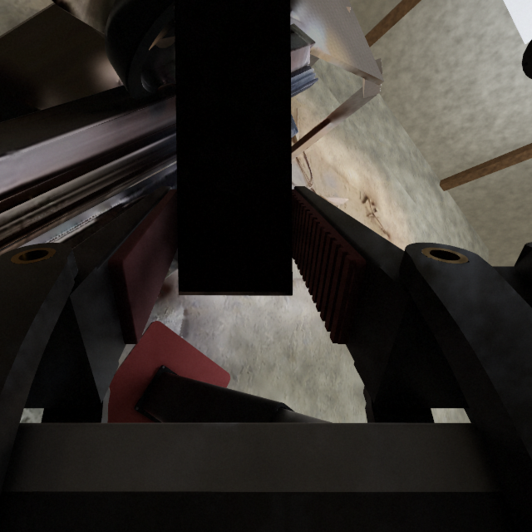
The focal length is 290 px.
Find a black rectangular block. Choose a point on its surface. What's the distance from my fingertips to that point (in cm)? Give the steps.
Where the fingertips would meet: pixel (232, 213), depth: about 12.2 cm
Black rectangular block: pixel (218, 193), depth: about 11.2 cm
Ahead = object depth - fingertip depth = 11.2 - 12.2 = -1.0 cm
Right of the fingertips: about -0.6 cm
Down from the fingertips: about -0.6 cm
Straight-line distance = sqrt(ahead^2 + right^2 + down^2) = sqrt((-1.0)^2 + (-0.6)^2 + (-0.6)^2) = 1.3 cm
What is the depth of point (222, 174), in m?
0.112
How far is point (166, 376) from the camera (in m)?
1.129
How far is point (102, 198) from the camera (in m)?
0.207
